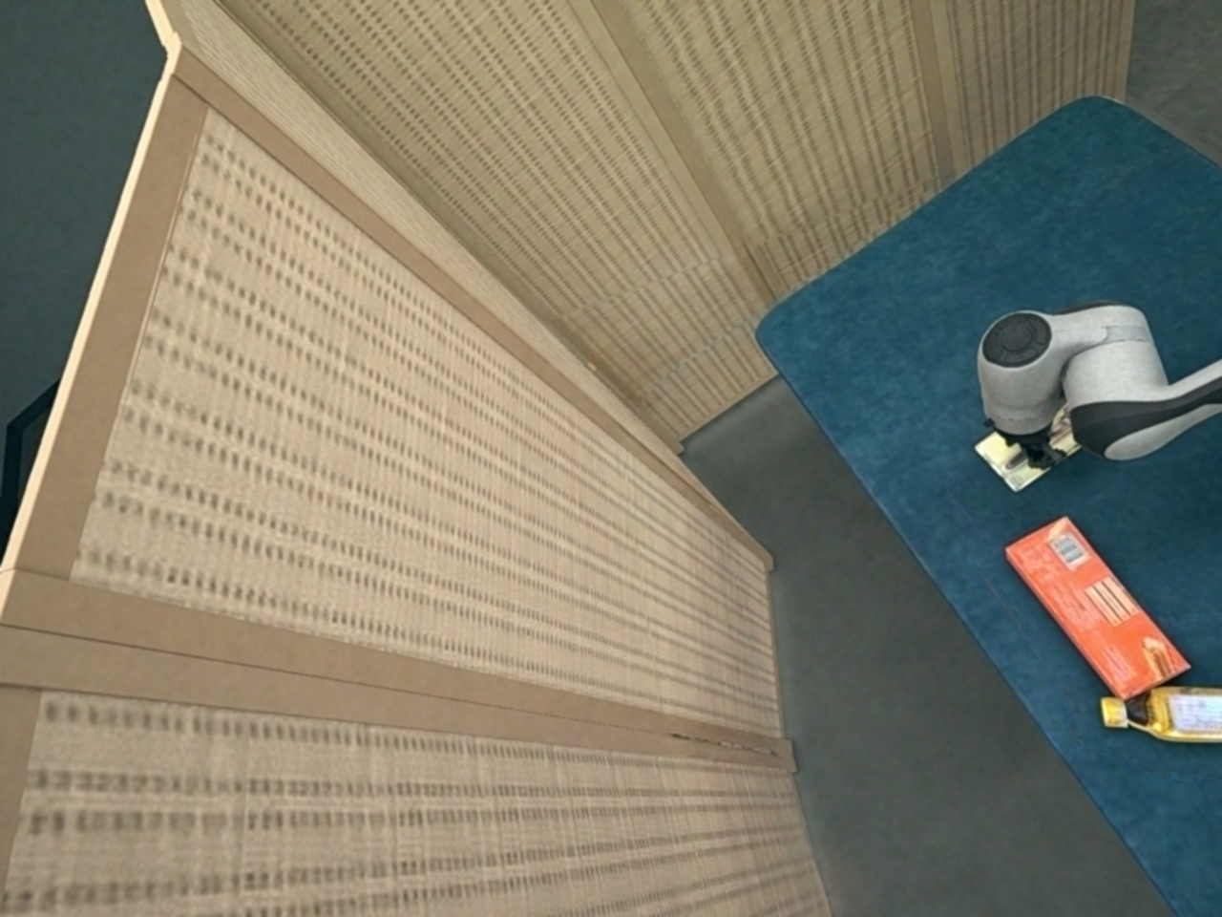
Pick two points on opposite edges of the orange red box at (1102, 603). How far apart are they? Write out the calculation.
True span ≈ 9.2 cm
Edges: (1066, 633), (1123, 588)
Apparent span = √((1123 − 1066)² + (633 − 588)²) = 73 px
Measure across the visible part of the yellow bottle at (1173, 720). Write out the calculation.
True span ≈ 6.3 cm
Edges: (1173, 687), (1173, 741)
Apparent span = 741 − 687 = 54 px
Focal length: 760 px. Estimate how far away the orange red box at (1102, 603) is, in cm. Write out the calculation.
Distance from the camera = focal length × true span / apparent span = 760 × 9.2 / 73 = 95.8 cm
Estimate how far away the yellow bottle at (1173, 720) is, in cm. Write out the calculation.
Distance from the camera = focal length × true span / apparent span = 760 × 6.3 / 54 = 88.7 cm
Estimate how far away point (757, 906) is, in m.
1.311
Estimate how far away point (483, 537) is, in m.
0.903
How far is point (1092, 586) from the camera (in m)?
1.007
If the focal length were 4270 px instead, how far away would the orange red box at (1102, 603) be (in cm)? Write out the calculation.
Distance from the camera = focal length × true span / apparent span = 4270 × 9.2 / 73 = 538.1 cm
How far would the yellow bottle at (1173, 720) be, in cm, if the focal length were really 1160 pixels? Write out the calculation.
Distance from the camera = focal length × true span / apparent span = 1160 × 6.3 / 54 = 135.3 cm
